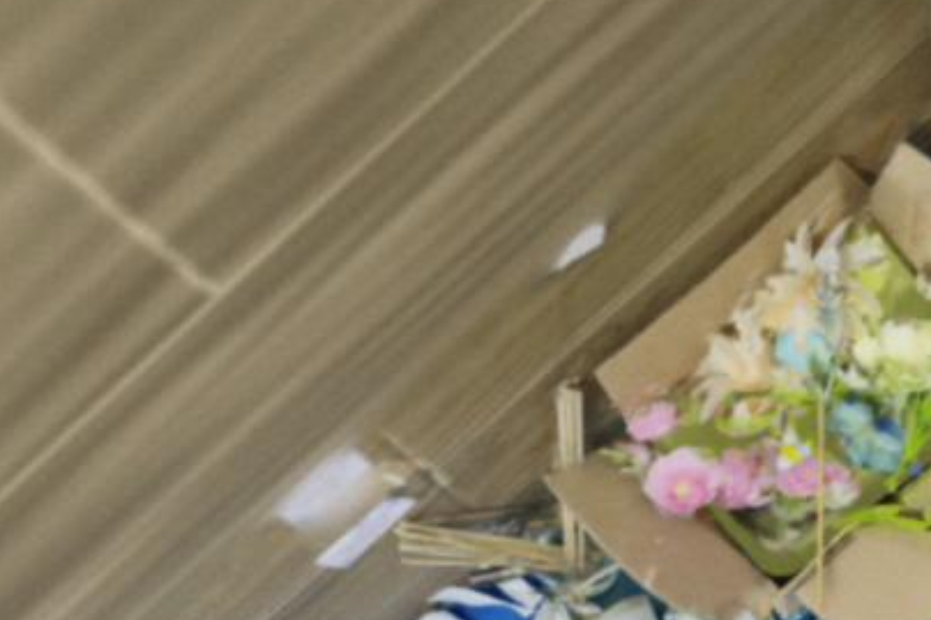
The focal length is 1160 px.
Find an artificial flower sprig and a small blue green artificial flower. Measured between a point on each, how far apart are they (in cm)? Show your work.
Artificial flower sprig: pixel (865, 519), depth ≈ 73.3 cm
Small blue green artificial flower: pixel (886, 441), depth ≈ 73.8 cm
Difference in the image plane ≈ 5.2 cm
Depth difference = 73.8 - 73.3 = 0.5 cm
Total distance = √(difference in the image plane² + depth difference²) = √(5.2² + 0.5²) = 5.2 cm
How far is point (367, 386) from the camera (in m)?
0.622
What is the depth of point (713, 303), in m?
0.764
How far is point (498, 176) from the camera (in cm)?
55.4
